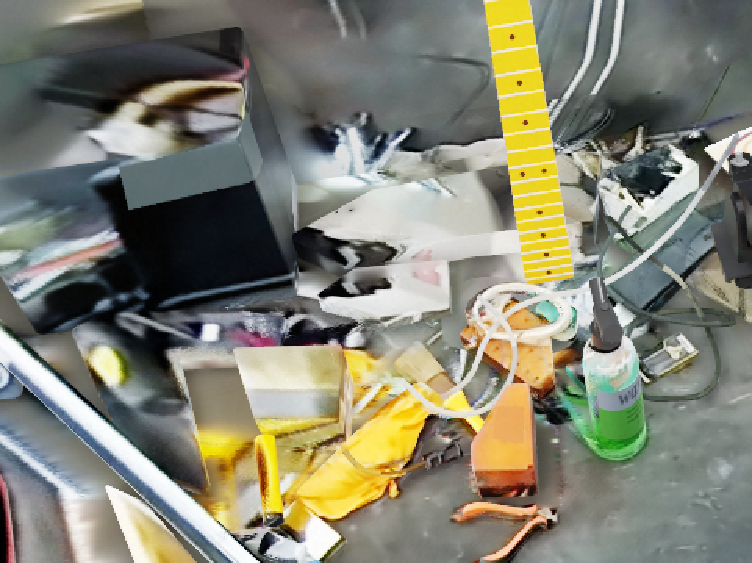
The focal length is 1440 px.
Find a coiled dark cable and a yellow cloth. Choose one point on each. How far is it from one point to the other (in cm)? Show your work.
Coiled dark cable: at (710, 387), depth ≈ 152.7 cm
Yellow cloth: at (386, 429), depth ≈ 152.9 cm
Difference across the image ≈ 34.5 cm
Depth difference = 152.9 - 152.7 = 0.2 cm
Distance = √(difference across the image² + depth difference²) = √(34.5² + 0.2²) = 34.5 cm
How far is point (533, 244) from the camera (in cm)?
162.8
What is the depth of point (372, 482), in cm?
150.5
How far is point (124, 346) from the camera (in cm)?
166.3
